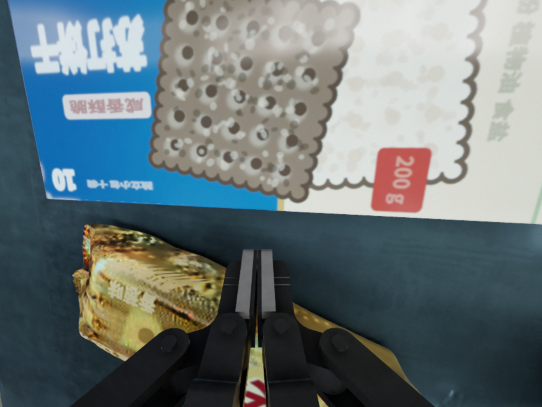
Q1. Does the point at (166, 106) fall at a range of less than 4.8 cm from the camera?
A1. no

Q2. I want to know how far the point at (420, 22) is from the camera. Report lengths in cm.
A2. Roughly 9.3 cm from the viewpoint.

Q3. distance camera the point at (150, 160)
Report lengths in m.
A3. Depth: 0.120 m.

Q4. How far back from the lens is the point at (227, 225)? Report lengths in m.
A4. Estimated at 0.174 m.

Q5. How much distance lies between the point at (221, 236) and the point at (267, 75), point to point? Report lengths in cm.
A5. ~10.4 cm

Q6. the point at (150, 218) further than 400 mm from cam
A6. no

